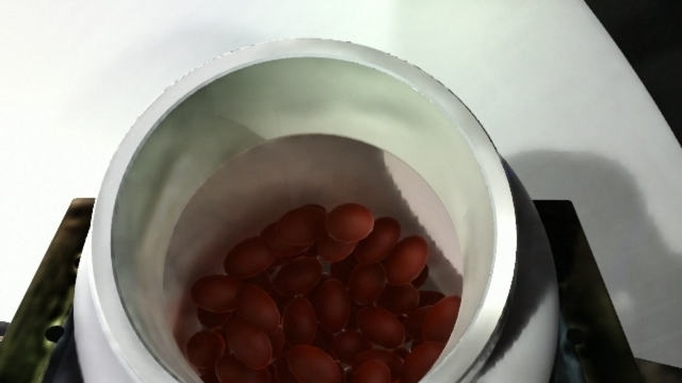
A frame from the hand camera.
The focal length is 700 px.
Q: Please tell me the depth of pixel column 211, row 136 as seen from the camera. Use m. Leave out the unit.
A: 0.070
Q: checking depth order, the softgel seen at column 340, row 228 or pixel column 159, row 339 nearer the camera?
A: pixel column 159, row 339
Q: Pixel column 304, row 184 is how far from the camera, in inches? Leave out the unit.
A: 4.9
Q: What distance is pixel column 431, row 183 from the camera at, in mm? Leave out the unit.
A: 75
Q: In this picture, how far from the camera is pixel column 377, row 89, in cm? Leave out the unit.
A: 6.6
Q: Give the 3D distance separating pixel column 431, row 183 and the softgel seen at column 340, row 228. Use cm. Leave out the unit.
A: 4.4
